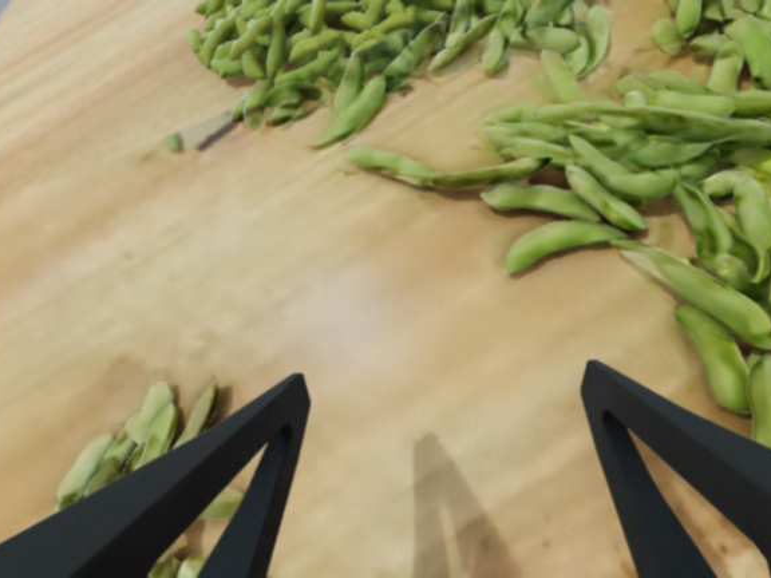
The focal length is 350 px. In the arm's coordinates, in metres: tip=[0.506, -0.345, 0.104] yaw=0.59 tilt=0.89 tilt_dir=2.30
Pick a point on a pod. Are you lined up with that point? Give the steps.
Pod: at (570, 229)
Spot straight below the gripper: (461, 392)
Error right in the image ≈ 0.057 m
Error up in the image ≈ 0.073 m
Image right, in the arm's axes = (cos(yaw), sin(yaw)) = (cos(0.59), sin(0.59)) = (0.831, 0.556)
Image up, in the arm's axes = (-sin(yaw), cos(yaw)) = (-0.556, 0.831)
Move = error right * image right + error up * image up = 0.057 * (0.831, 0.556) + 0.073 * (-0.556, 0.831) = (0.007, 0.092) m
New position = tip + move = (0.506, -0.345) + (0.007, 0.092) = (0.513, -0.253) m
Distance to move = sqrt(0.007^2 + 0.092^2) = 0.092 m
Lined up (within 0.02 m)? 0.092 >= 0.02, so no
